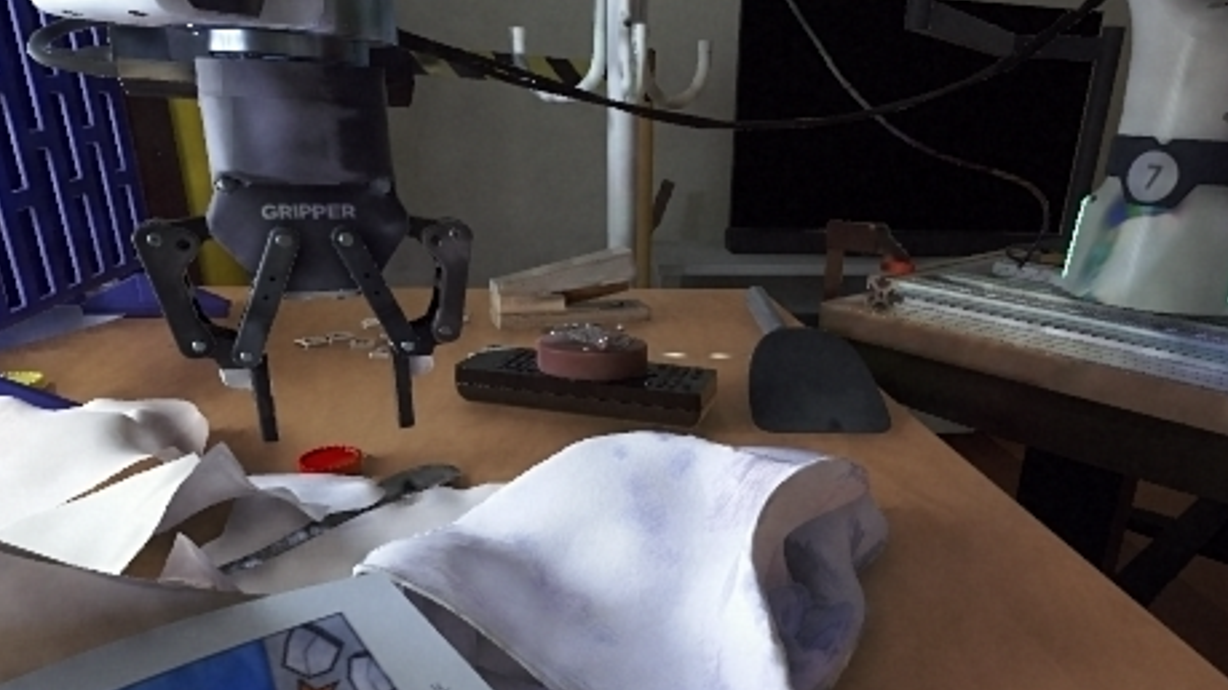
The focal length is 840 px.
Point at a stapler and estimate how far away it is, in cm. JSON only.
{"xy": [600, 271], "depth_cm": 73.0}
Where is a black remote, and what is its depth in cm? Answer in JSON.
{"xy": [488, 370], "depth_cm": 52.2}
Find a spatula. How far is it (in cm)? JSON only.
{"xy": [825, 365], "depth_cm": 57.3}
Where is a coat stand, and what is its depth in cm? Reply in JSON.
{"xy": [614, 14], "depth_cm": 101.6}
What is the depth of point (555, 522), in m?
0.313
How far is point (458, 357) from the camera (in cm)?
63.6
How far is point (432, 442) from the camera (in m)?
0.481
